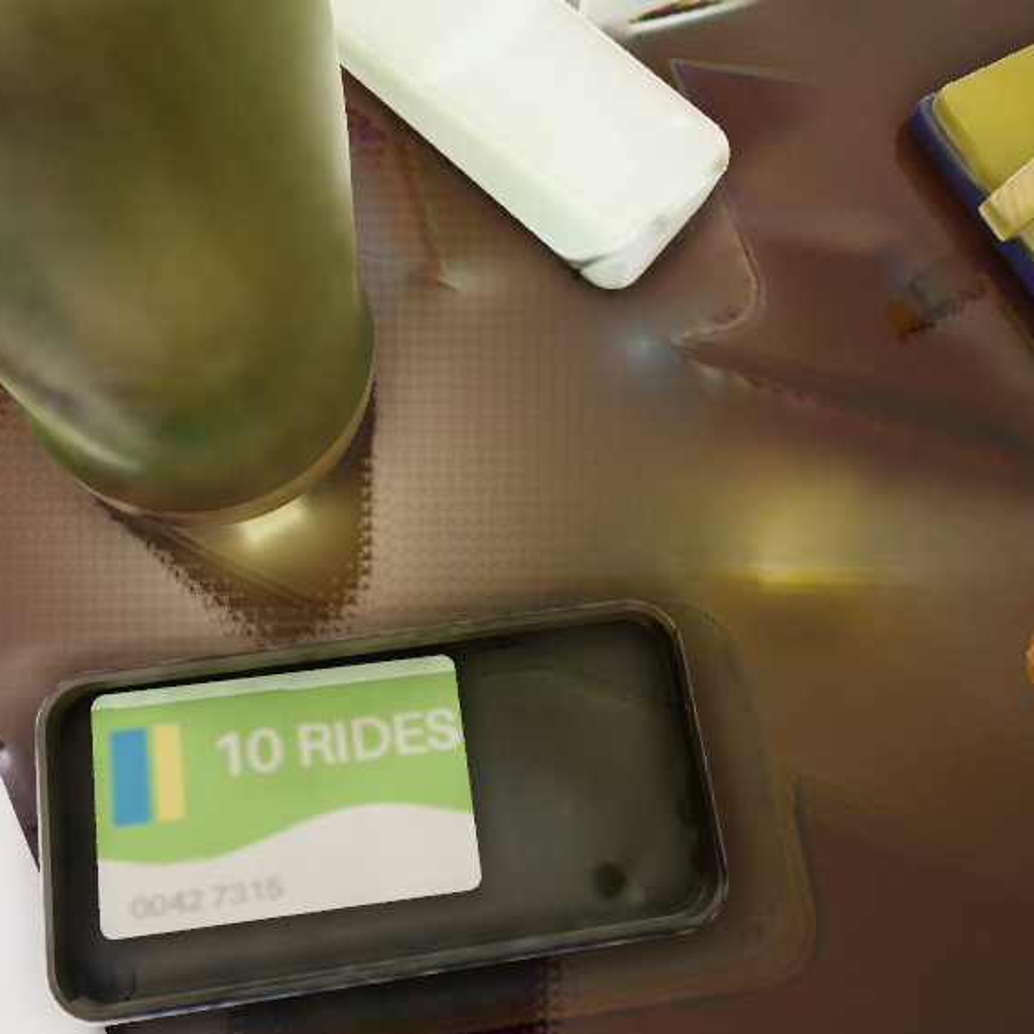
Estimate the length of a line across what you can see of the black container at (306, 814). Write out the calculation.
Physical size ≈ 15.0 cm
Endpoints: (40, 857), (705, 752)
Apparent size = √((705 - 40)² + (857 - 752)²) = 673 px
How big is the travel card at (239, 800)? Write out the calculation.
Physical size ≈ 8.3 cm
Endpoints: (96, 818), (468, 772)
Apparent size = √((468 - 96)² + (818 - 772)²) = 375 px
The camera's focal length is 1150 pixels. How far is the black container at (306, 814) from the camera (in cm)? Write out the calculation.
Distance = focal length · physical size / apparent size = 1150 · 15.0 / 673 = 25.6 cm
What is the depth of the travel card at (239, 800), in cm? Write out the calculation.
Distance = focal length · physical size / apparent size = 1150 · 8.3 / 375 = 25.5 cm
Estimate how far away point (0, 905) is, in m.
0.25
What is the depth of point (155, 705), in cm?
26.1
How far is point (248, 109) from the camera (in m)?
0.14
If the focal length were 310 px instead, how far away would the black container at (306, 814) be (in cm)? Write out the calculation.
Distance = focal length · physical size / apparent size = 310 · 15.0 / 673 = 6.9 cm
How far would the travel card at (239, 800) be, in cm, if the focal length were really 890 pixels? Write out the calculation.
Distance = focal length · physical size / apparent size = 890 · 8.3 / 375 = 19.7 cm
